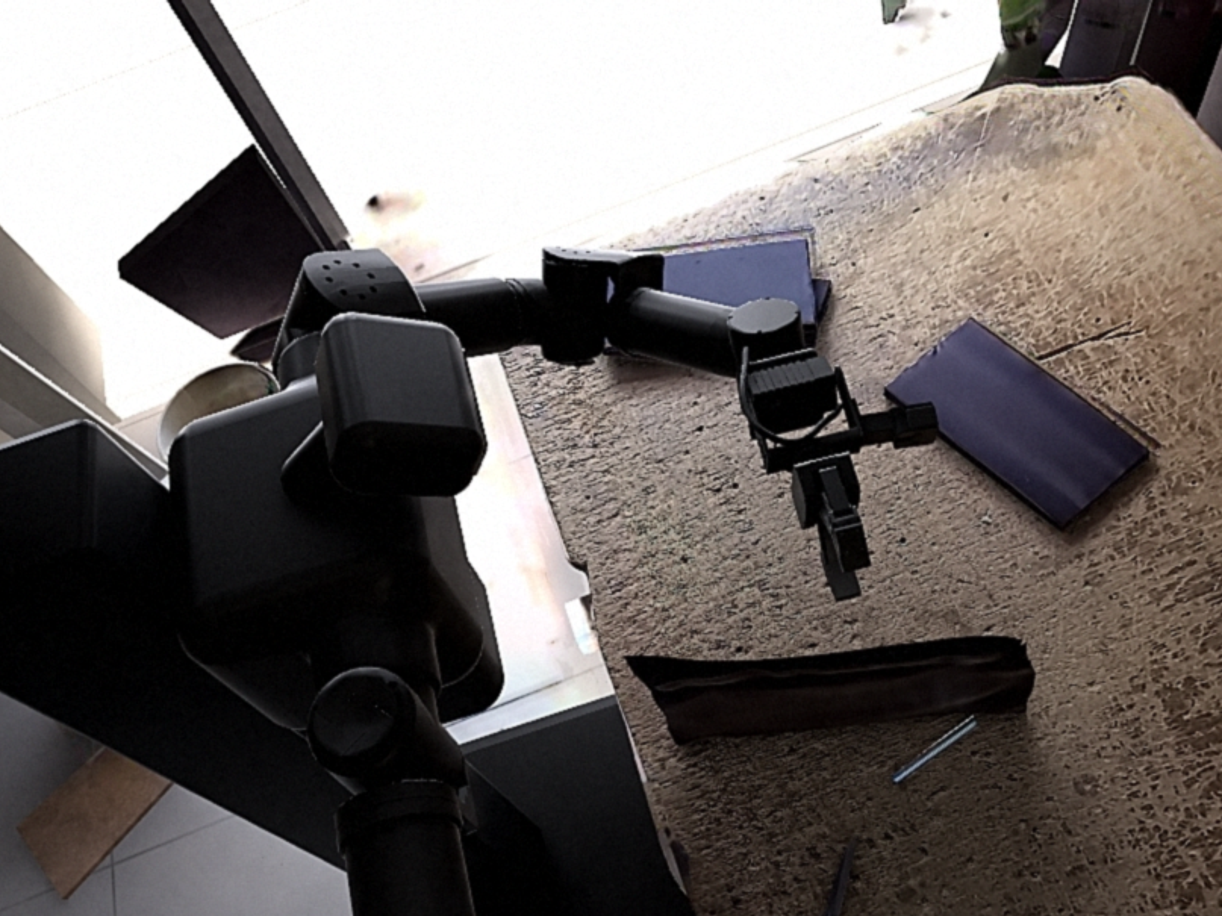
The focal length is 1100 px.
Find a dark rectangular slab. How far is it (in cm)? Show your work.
Position in the image: (1022, 429)
Endpoints: (926, 352), (1109, 493)
Size in the image = √((1109 − 926)² + (493 − 352)²) = 231 px
Physical size ≈ 31.8 cm
Distance from the camera = focal length × physical size ÷ size in the image = 1100 × 31.8 ÷ 231 = 151.4 cm
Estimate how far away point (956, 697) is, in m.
1.26
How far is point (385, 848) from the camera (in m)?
0.79
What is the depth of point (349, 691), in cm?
83.5
